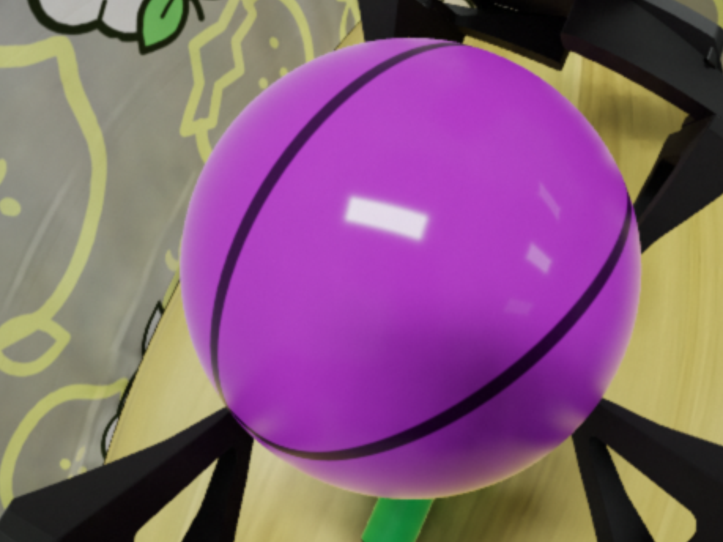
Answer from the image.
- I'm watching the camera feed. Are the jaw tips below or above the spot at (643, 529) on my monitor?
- In the photo, the jaw tips are above the spot at (643, 529).
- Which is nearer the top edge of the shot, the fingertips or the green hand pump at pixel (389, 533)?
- The fingertips are closer to the top edge than the green hand pump at pixel (389, 533).
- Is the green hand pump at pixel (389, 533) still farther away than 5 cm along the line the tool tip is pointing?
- no
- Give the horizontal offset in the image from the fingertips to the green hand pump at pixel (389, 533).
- About 0.8 cm left.
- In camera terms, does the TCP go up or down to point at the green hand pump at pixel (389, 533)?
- Down in the wrist-cam view.
